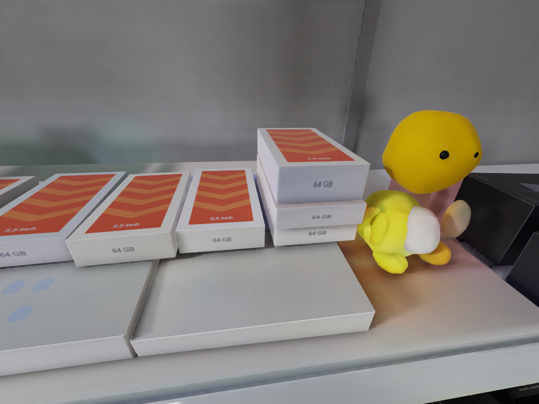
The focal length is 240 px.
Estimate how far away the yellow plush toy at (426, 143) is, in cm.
20.0
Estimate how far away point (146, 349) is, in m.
0.160
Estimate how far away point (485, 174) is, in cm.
33.7
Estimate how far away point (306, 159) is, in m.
0.208
